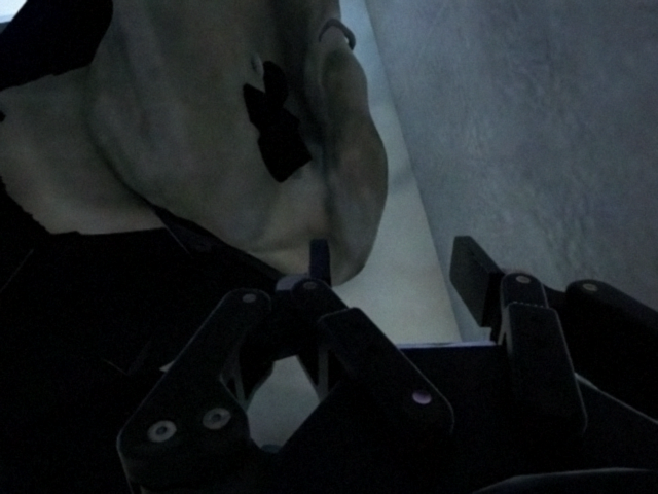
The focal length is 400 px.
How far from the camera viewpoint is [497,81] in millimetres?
194

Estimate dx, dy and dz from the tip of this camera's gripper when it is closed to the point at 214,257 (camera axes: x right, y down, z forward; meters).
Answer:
(-0.095, 0.003, 0.065)

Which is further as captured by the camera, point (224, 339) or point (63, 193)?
point (63, 193)

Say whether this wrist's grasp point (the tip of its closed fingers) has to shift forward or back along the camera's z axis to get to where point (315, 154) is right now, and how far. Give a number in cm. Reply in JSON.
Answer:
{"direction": "forward", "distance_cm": 7.7}

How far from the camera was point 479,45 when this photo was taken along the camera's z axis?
0.657ft

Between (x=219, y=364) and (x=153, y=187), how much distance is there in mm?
138

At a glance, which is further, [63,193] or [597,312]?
[63,193]

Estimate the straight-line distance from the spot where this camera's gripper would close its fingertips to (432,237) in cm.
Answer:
13.2

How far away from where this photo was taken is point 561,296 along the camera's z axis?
0.415ft

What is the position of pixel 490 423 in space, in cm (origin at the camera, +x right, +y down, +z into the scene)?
(3.2, 3.5, 7.9)

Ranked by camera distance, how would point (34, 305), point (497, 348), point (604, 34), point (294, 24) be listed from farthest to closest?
point (294, 24) > point (34, 305) > point (604, 34) > point (497, 348)

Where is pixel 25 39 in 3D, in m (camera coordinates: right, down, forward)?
(-0.172, -0.118, 0.225)

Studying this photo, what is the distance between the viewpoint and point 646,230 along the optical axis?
140 mm

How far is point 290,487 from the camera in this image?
0.068m

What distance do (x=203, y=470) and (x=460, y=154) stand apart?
21.6 cm

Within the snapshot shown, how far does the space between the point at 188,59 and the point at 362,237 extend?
12.5cm

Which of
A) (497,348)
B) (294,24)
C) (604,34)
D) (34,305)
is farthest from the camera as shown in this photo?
(294,24)

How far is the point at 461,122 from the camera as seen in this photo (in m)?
0.230

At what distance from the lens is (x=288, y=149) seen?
0.758 feet

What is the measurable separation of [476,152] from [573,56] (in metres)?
0.074

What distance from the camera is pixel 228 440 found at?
74 millimetres

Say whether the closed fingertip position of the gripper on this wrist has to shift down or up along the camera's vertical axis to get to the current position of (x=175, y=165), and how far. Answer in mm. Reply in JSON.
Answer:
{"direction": "up", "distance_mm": 43}

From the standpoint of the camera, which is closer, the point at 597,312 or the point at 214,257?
the point at 597,312

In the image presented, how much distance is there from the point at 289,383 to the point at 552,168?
19.6 cm

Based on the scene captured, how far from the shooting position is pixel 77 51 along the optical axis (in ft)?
0.772

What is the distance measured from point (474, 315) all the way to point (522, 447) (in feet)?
0.255

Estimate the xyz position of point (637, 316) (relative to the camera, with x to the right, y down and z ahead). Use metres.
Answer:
(0.083, 0.019, 0.107)
